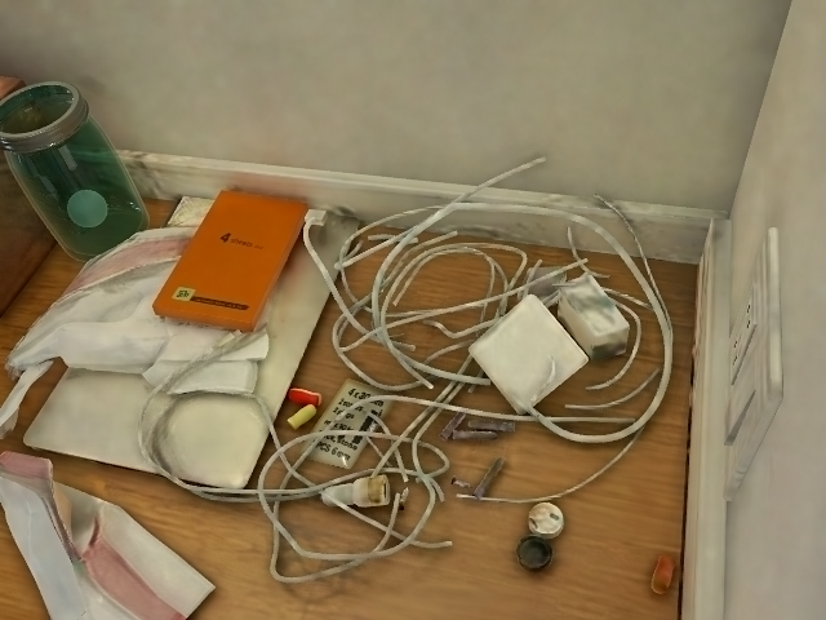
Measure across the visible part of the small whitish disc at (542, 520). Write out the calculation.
Real span ≈ 2.6 cm
Edge pixels: (528, 520), (564, 520)
Span in pixels = 564 - 528 = 36 px
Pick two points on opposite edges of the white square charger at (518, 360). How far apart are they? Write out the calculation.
Real span ≈ 7.1 cm
Edge pixels: (493, 381), (561, 325)
Span in pixels = √((561 - 493)² + (381 - 325)²) = 88 px
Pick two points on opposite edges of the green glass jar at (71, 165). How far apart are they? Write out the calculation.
Real span ≈ 9.5 cm
Edge pixels: (24, 194), (111, 142)
Span in pixels = √((111 - 24)² + (194 - 142)²) = 101 px
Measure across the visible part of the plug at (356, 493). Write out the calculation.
Real span ≈ 4.4 cm
Edge pixels: (333, 497), (389, 489)
Span in pixels = √((389 - 333)² + (497 - 489)²) = 57 px
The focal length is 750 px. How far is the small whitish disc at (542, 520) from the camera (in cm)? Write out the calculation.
Depth = focal length × real span / span in pixels = 750 × 2.6 / 36 = 54.2 cm
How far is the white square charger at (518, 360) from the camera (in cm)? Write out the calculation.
Depth = focal length × real span / span in pixels = 750 × 7.1 / 88 = 60.5 cm
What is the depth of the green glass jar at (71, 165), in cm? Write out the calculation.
Depth = focal length × real span / span in pixels = 750 × 9.5 / 101 = 70.5 cm
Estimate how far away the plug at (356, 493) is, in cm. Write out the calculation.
Depth = focal length × real span / span in pixels = 750 × 4.4 / 57 = 57.9 cm
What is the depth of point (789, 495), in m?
0.346
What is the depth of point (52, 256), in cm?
81.2
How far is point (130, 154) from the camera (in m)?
0.817
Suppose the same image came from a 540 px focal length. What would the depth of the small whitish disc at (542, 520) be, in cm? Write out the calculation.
Depth = focal length × real span / span in pixels = 540 × 2.6 / 36 = 39.0 cm
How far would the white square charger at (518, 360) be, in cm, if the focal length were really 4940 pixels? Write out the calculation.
Depth = focal length × real span / span in pixels = 4940 × 7.1 / 88 = 398.6 cm
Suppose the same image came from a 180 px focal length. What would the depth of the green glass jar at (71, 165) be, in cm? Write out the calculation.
Depth = focal length × real span / span in pixels = 180 × 9.5 / 101 = 16.9 cm
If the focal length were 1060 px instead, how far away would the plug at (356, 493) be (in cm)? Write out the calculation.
Depth = focal length × real span / span in pixels = 1060 × 4.4 / 57 = 81.8 cm
